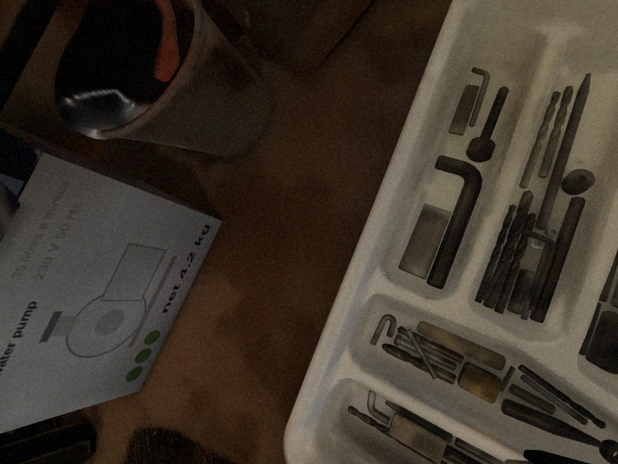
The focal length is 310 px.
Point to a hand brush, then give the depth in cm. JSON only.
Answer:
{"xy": [161, 451], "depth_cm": 30.7}

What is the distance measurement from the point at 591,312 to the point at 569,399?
65 millimetres

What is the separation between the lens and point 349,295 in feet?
0.753

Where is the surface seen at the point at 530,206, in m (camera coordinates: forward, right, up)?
(0.255, 0.180, 0.021)

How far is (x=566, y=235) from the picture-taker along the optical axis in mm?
236

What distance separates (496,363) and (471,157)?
166 mm

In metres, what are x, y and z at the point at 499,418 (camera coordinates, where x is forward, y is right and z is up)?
(0.230, 0.139, -0.136)

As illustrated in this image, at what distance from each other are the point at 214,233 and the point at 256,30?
0.236 m

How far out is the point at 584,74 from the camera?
0.261 meters

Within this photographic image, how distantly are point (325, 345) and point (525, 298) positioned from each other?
6.09 inches

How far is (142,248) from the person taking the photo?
27.9 centimetres

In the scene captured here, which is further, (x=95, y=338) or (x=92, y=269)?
(x=95, y=338)

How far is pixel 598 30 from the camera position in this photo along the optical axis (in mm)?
237

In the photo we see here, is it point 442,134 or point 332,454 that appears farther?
point 442,134

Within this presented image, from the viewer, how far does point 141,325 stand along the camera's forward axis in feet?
1.027

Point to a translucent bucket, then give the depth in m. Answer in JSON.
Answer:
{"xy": [191, 76], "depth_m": 0.232}

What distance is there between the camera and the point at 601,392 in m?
0.194

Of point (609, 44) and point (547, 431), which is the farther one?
point (609, 44)

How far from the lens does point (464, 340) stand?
9.75 inches
